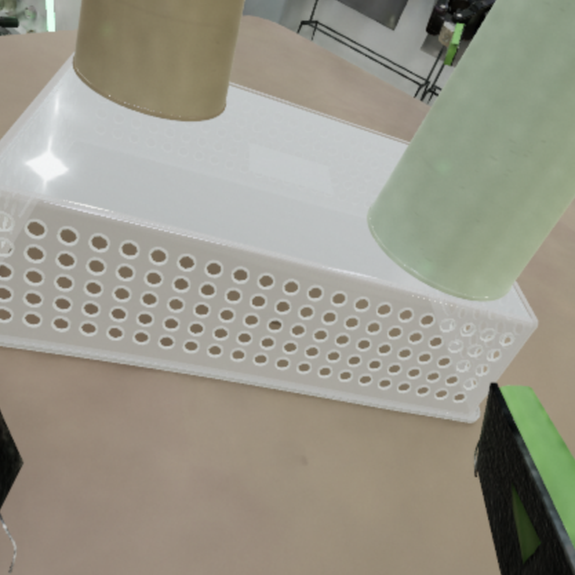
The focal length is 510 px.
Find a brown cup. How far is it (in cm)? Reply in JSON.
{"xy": [174, 17], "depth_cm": 24.4}
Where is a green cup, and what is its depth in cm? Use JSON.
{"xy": [465, 197], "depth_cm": 22.2}
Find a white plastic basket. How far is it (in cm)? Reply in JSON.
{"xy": [277, 193], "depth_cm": 26.6}
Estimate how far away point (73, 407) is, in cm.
22.6
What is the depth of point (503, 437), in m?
0.079
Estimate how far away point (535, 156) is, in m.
0.205
